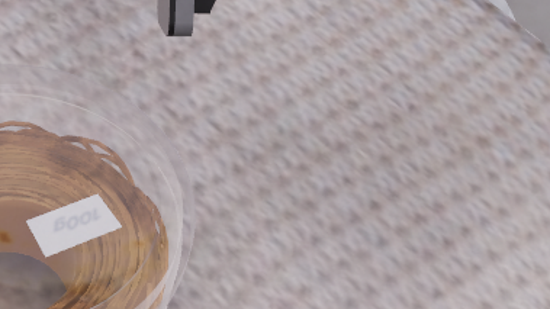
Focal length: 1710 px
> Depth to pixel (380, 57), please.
The distance from the camera to pixel (380, 57) is 56 centimetres.
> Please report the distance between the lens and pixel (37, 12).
From the look of it, pixel (37, 12) is 55 centimetres from the camera.
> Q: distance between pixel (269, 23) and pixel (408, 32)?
The distance of pixel (269, 23) from pixel (408, 32) is about 5 centimetres.
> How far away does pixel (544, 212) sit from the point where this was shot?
The estimated depth of pixel (544, 212) from the camera is 54 centimetres.
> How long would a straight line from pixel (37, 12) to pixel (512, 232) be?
The distance of pixel (37, 12) from pixel (512, 232) is about 17 centimetres.
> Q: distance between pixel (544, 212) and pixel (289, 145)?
The segment joining pixel (544, 212) and pixel (289, 145) has a length of 8 centimetres.
